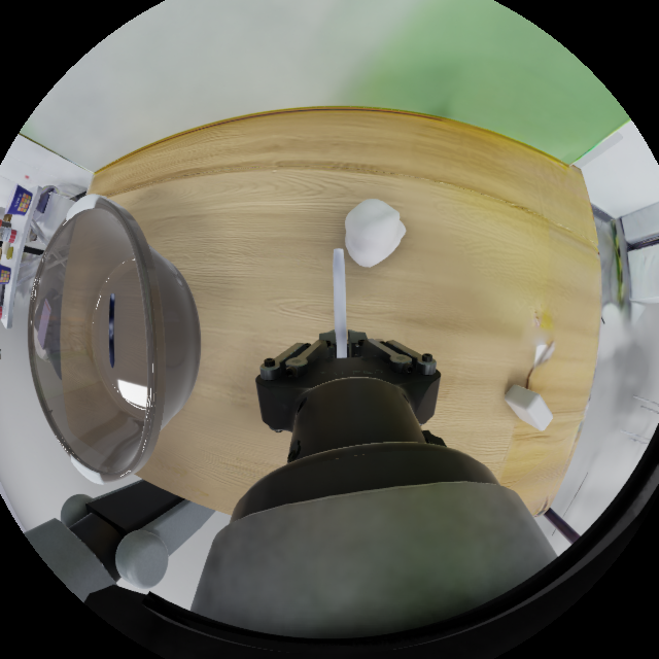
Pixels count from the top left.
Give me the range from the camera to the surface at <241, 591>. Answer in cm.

It's about 1.7 cm away.

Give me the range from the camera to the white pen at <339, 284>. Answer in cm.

It's about 22.1 cm away.

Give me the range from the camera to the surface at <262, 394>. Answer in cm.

It's about 11.5 cm away.

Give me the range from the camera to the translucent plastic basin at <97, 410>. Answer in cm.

It's about 30.4 cm away.

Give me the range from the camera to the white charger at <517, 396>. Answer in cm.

It's about 28.2 cm away.

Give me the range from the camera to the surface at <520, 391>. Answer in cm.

It's about 28.3 cm away.

